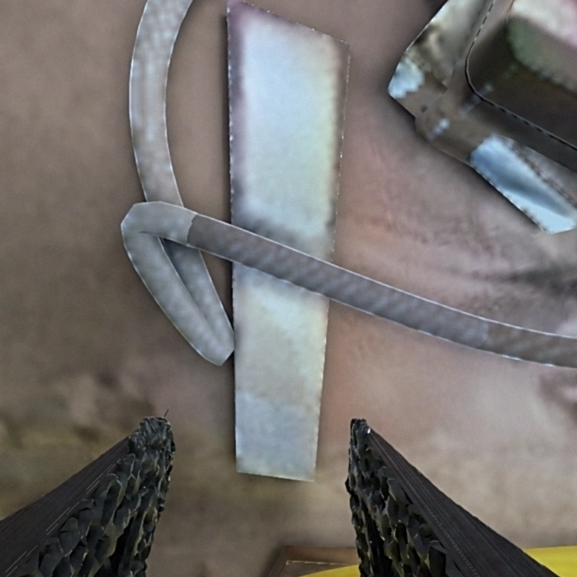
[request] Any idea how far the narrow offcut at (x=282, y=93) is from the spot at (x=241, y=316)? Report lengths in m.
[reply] Roughly 0.063 m.
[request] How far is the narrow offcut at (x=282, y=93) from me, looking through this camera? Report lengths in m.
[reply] 0.103 m from the camera.
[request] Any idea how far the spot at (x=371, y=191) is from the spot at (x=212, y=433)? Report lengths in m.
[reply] About 0.092 m, straight-line.
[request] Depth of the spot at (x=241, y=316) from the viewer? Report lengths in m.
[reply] It's 0.105 m away.
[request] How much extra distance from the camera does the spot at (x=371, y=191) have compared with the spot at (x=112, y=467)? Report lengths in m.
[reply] 0.051 m more distance.
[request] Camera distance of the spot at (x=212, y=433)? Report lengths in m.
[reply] It's 0.113 m away.
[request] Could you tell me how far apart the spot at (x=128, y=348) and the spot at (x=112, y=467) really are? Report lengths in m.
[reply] Just about 0.055 m.
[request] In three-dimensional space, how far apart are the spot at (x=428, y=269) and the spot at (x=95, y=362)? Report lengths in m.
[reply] About 0.111 m.
